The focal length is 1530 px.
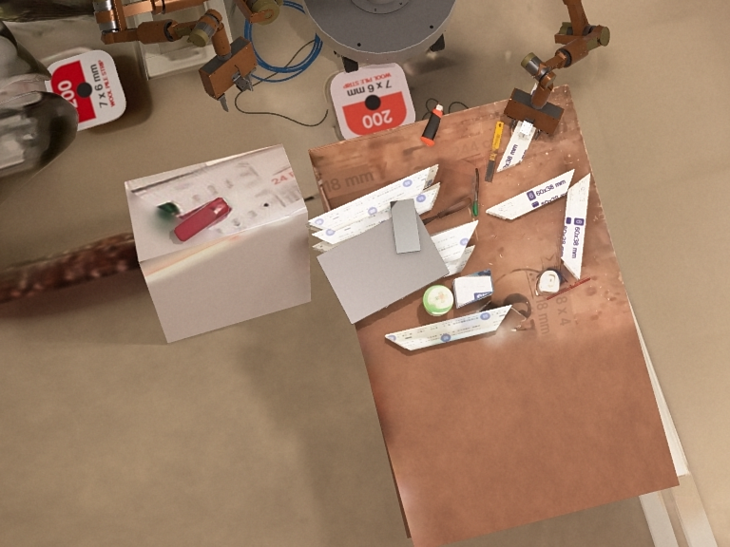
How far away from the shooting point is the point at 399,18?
5068 mm

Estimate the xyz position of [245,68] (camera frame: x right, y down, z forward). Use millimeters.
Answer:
(-316, -543, 4063)

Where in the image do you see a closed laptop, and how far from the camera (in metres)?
(355, 279), 4.380 metres

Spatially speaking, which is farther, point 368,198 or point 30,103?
point 30,103

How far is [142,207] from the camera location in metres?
4.478

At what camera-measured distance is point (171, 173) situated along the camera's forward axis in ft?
14.721

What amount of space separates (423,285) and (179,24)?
3.388 feet

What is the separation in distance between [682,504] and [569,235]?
1243mm

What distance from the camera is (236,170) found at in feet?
14.705

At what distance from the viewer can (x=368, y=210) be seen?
4425mm

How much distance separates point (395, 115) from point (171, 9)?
1370mm

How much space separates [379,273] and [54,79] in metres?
1.620

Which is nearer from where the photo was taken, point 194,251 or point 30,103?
point 194,251

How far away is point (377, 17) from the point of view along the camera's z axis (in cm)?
506.9

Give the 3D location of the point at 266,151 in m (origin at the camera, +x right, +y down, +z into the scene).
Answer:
(-0.289, -0.358, 4.492)

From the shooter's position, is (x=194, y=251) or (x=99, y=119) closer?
(x=194, y=251)

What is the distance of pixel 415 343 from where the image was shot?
4417mm

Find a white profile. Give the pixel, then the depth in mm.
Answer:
[545, 191], 4469 mm

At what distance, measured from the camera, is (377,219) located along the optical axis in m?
4.428
